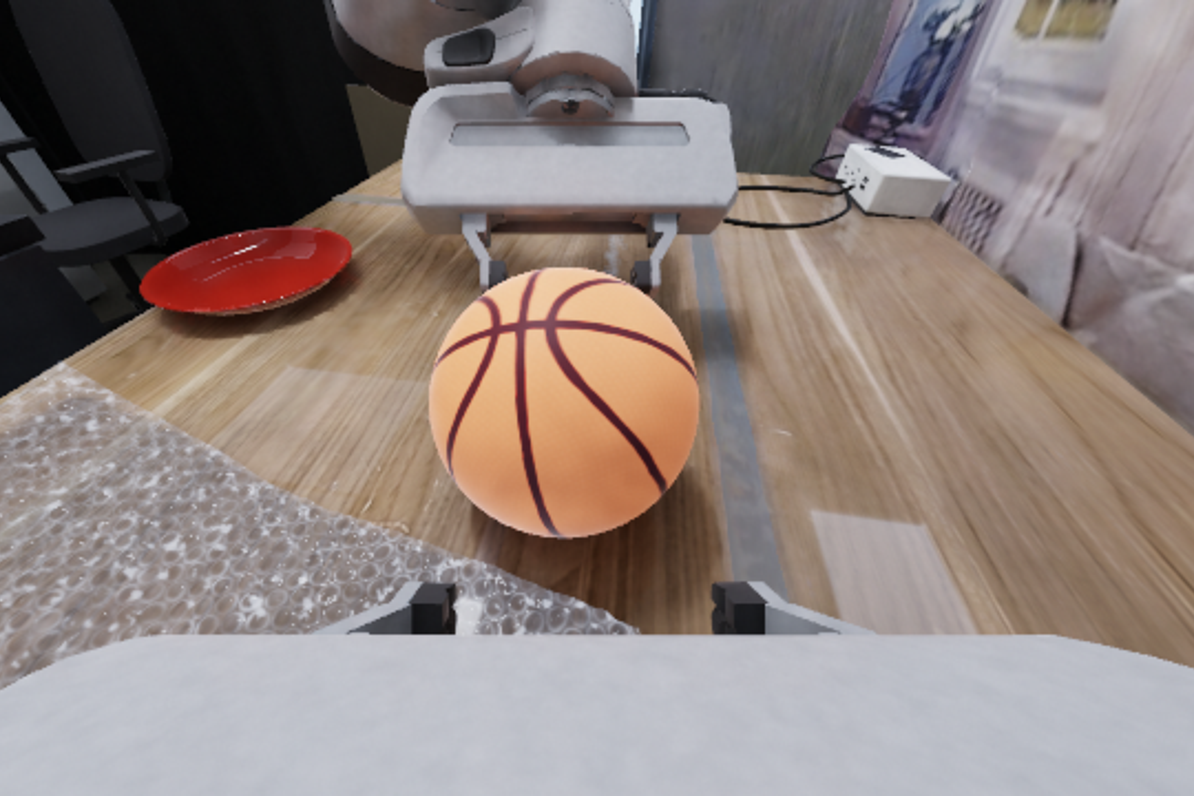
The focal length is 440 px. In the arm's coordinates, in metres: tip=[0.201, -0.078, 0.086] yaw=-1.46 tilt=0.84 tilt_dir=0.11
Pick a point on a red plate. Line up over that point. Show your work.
Red plate: at (310, 262)
Going straight down, the gripper lands at: (578, 657)
Error right in the picture ≈ -0.245 m
Error up in the picture ≈ 0.349 m
Picture right, in the arm's axes = (cos(yaw), sin(yaw)) = (cos(-1.46), sin(-1.46)) = (0.111, -0.994)
Picture up, in the arm's axes = (-sin(yaw), cos(yaw)) = (0.994, 0.111)
Move = error right × picture right + error up × picture up = -0.245 × (0.111, -0.994) + 0.349 × (0.994, 0.111) = (0.320, 0.282) m
Goal = tip + move = (0.201, -0.078) + (0.320, 0.282) = (0.521, 0.204) m
Distance to move = √(0.320² + 0.282²) = 0.427 m
Lined up already (within 0.02 m)? 0.427 ≥ 0.02, so no
